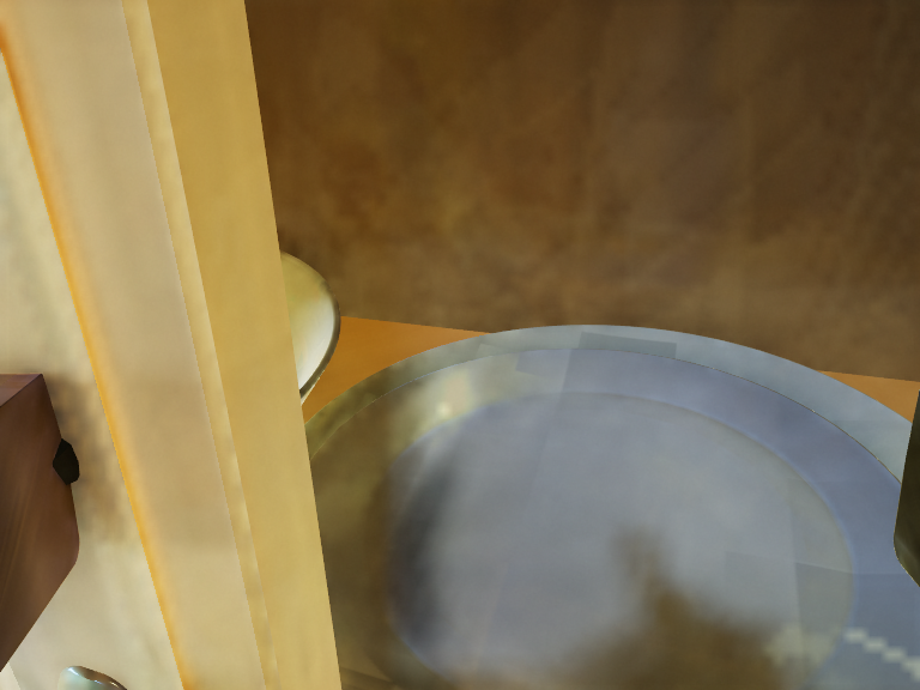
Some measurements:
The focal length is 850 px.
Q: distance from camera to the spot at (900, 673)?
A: 23.9cm.
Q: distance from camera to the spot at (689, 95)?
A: 39.2cm.
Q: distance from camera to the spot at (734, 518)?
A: 30.0cm.
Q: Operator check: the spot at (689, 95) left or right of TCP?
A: Right.
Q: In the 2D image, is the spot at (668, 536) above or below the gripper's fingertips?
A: Below.
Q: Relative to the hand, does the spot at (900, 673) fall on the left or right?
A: Right.
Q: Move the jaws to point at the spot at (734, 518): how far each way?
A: Right 9.4cm, then down 11.8cm.
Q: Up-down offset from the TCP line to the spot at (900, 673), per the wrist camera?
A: Down 12.7cm.
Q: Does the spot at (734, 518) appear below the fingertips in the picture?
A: Yes.
